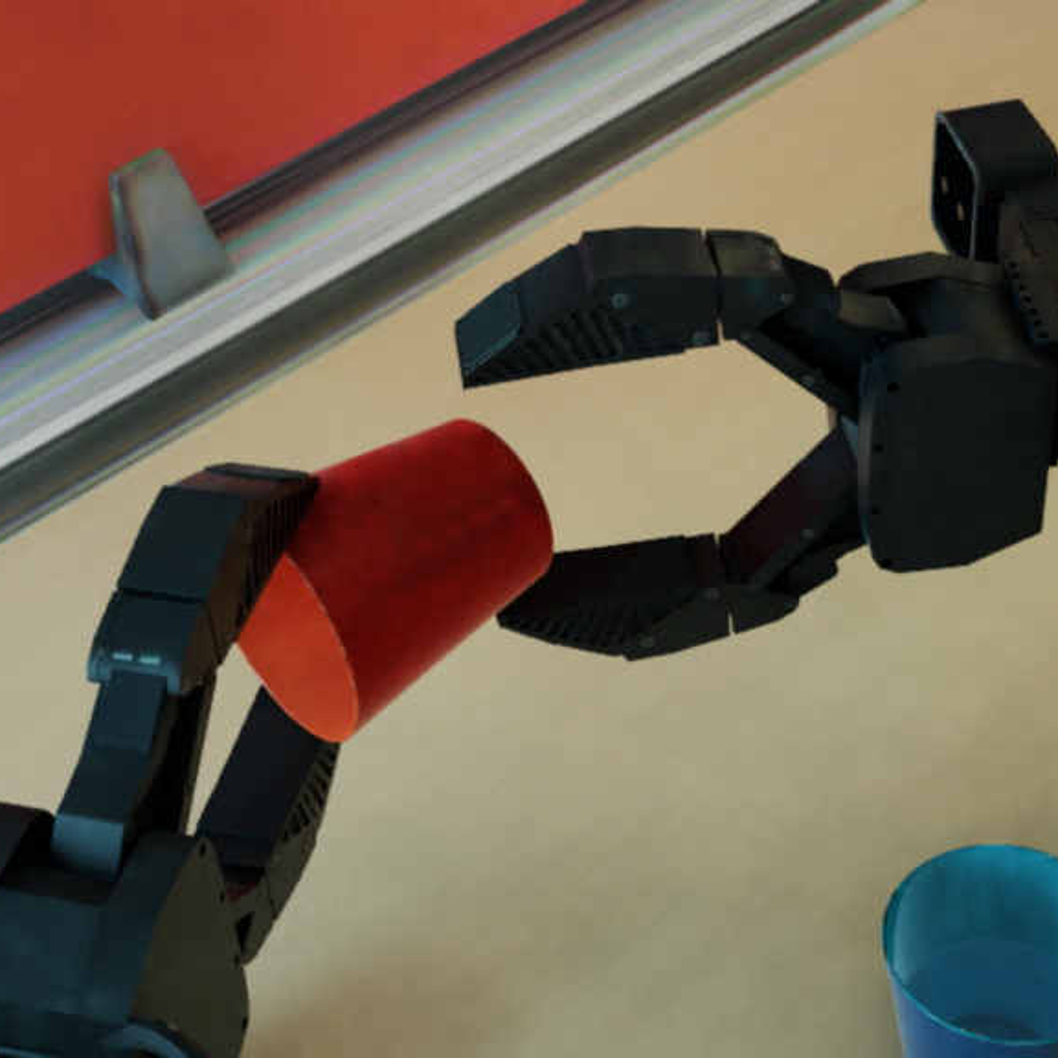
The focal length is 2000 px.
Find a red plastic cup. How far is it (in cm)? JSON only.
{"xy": [351, 641], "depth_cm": 54.3}
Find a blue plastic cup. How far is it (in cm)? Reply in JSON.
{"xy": [1044, 959], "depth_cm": 67.2}
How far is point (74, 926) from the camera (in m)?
0.449
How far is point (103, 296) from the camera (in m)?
1.005
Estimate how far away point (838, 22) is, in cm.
123.3
